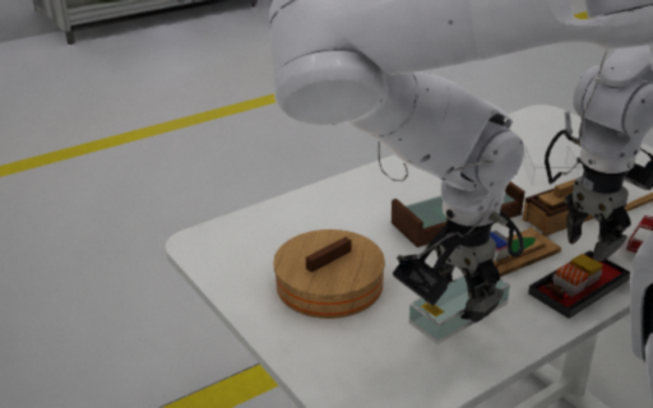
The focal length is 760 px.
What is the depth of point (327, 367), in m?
1.058
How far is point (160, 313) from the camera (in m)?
2.205
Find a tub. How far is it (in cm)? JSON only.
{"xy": [364, 302], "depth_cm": 115.3}
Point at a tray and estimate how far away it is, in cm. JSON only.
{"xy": [614, 272], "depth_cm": 121.8}
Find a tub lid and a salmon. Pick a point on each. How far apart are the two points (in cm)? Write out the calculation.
Tub lid: pixel (338, 264), depth ≈ 118.6 cm
Salmon: pixel (563, 272), depth ≈ 116.5 cm
Offset across the image ≈ 34.5 cm
Depth offset = 118.6 - 116.5 = 2.1 cm
Distance = √(offset across the image² + depth offset²) = √(34.5² + 2.1²) = 34.6 cm
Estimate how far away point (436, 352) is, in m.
1.080
